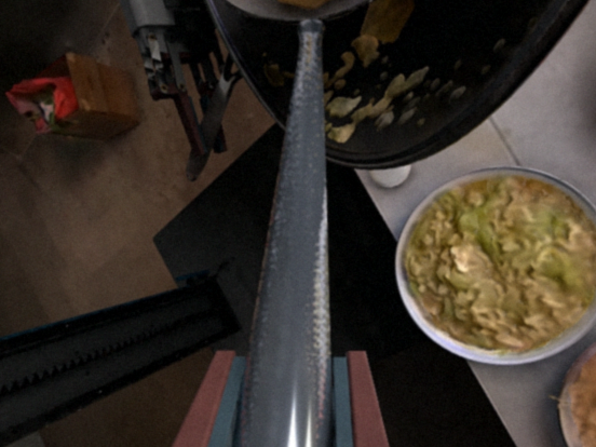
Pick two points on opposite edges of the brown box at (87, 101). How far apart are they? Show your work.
True span ≈ 34.5 cm
Opposite edges: (76, 53), (96, 140)
Apparent span = √((96 − 76)² + (140 − 53)²) = 89 px
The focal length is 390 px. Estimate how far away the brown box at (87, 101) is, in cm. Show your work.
Distance from the camera = focal length × true span ÷ apparent span = 390 × 34.5 ÷ 89 = 151.2 cm
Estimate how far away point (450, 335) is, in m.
0.40
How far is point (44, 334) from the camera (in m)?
0.61
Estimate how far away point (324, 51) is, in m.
0.32
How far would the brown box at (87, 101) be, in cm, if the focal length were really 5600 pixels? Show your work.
Distance from the camera = focal length × true span ÷ apparent span = 5600 × 34.5 ÷ 89 = 2170.8 cm
